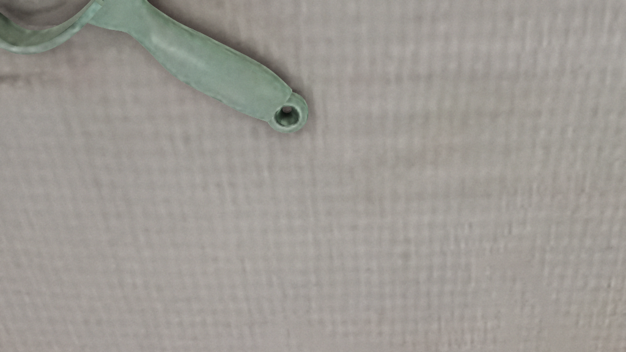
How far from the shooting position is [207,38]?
0.374m

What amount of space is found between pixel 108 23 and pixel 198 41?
45mm

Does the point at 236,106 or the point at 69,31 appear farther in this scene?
the point at 236,106

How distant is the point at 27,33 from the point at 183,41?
79 millimetres

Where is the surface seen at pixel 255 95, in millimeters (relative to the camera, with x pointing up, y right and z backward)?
(43, -31, -384)

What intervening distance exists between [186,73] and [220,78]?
0.017 metres

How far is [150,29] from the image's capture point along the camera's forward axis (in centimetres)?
36.0

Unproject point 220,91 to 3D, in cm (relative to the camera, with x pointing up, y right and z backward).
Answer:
(4.4, -4.8, -38.0)

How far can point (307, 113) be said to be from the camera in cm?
40.2

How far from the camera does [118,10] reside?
355mm

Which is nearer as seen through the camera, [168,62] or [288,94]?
[168,62]

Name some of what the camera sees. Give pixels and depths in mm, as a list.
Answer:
- lint roller (191, 54): 366 mm

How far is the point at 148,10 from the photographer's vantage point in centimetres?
35.7

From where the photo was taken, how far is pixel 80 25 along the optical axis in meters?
0.350

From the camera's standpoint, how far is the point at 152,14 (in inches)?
14.11

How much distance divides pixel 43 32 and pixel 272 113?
0.407 ft

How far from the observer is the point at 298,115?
1.317 ft
